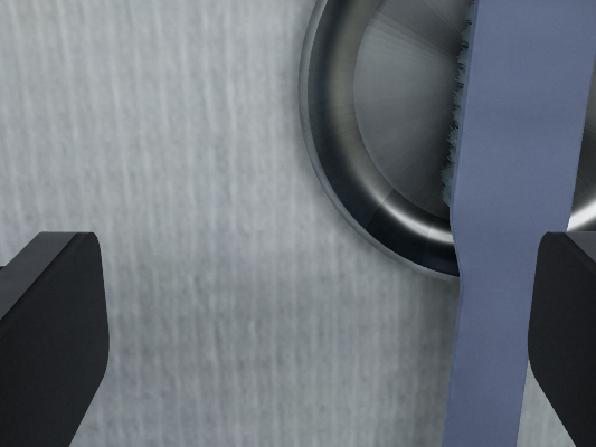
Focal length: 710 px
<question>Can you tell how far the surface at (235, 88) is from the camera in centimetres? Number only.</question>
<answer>24.6</answer>
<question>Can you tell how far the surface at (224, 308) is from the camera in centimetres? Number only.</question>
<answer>27.3</answer>
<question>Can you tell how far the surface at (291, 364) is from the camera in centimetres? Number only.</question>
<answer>28.1</answer>
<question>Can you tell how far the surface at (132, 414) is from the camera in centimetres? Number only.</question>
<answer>28.8</answer>
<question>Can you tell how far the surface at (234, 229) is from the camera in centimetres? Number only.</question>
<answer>26.2</answer>
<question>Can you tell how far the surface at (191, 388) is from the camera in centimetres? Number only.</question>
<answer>28.5</answer>
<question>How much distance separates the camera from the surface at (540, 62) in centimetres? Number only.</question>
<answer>21.1</answer>
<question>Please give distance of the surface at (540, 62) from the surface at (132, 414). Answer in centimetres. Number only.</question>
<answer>20.2</answer>
